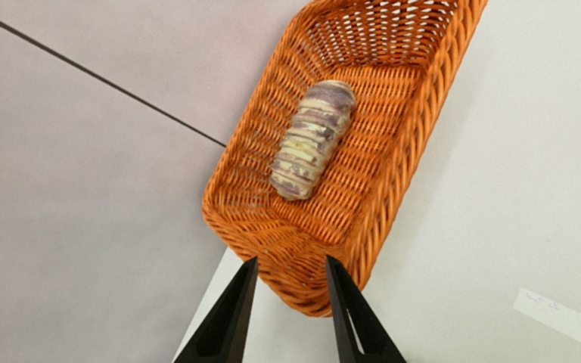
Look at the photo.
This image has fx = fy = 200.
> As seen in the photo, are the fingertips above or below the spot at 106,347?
Above.
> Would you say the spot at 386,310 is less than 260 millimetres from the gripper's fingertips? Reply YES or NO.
YES.
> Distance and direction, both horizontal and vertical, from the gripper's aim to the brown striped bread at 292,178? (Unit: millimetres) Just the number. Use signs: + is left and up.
(-2, 15)
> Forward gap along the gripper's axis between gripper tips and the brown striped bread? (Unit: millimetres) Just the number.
116
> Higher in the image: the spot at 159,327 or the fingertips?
The fingertips.
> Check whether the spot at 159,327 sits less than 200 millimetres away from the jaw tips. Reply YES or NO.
NO.
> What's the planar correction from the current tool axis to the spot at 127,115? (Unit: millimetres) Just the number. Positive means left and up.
(156, 81)
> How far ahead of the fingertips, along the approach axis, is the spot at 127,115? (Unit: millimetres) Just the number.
108
